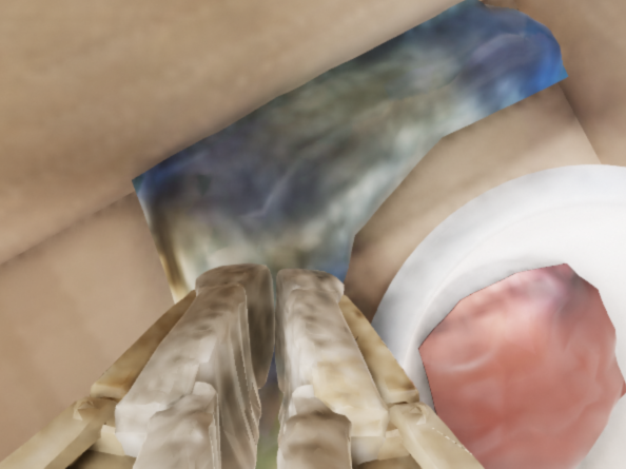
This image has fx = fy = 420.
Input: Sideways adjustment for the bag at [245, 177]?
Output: 1.0 cm to the left
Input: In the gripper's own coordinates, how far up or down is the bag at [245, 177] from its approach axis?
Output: 1.9 cm up
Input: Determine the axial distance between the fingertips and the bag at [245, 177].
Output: About 2.7 cm
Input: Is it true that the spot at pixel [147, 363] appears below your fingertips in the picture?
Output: Yes
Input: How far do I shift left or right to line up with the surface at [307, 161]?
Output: 0.8 cm to the right
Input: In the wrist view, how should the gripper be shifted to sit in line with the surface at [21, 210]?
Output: 6.4 cm to the left and 1.8 cm up
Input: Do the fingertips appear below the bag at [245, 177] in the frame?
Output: Yes
